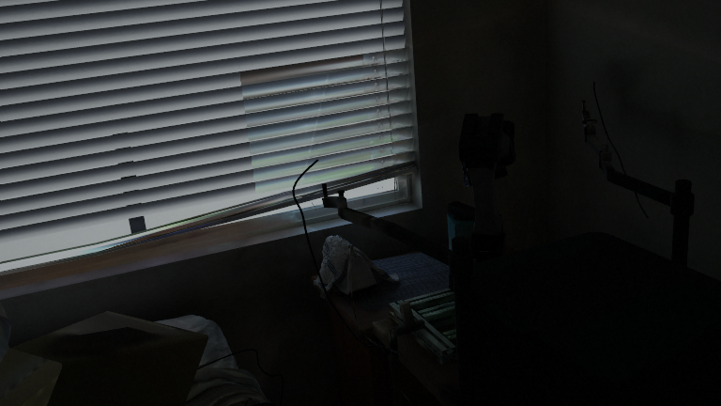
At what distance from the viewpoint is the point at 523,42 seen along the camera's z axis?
102.51 inches

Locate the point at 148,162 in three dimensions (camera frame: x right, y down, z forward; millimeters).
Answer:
(-623, -120, 2305)

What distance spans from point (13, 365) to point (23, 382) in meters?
0.07

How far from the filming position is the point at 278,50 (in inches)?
93.05

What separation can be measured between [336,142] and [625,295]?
50.54 inches

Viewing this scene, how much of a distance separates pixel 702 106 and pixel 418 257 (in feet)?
3.15

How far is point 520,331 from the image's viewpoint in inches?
52.73

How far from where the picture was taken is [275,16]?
91.52 inches

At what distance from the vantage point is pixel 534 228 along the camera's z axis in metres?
2.84

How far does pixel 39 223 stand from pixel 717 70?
1870 millimetres

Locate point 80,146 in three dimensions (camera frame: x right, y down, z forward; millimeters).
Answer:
(-796, -161, 2226)

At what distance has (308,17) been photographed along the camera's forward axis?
7.769 ft

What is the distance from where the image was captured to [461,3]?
2484 millimetres

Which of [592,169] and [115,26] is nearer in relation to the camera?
[115,26]

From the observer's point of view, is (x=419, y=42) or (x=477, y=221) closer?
(x=477, y=221)

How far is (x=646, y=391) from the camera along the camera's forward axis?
113.5cm
